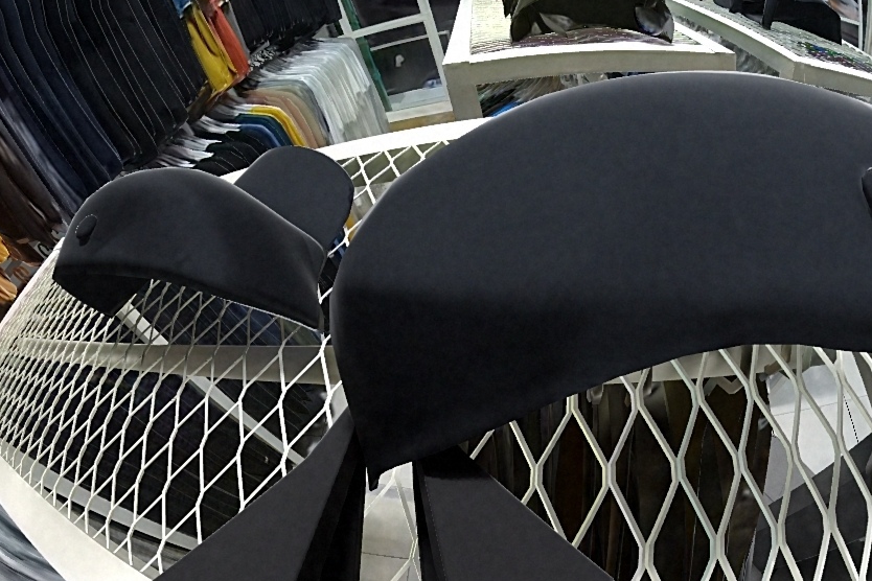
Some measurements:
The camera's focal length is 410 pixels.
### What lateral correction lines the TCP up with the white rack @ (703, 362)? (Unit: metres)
Looks like 0.122 m right.

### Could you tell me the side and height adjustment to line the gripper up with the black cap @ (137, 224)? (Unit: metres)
You'd go 0.123 m left and 0.034 m up.

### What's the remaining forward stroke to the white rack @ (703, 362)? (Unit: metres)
The white rack @ (703, 362) is 0.018 m ahead.

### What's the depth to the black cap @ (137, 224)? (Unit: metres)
0.165 m or so.

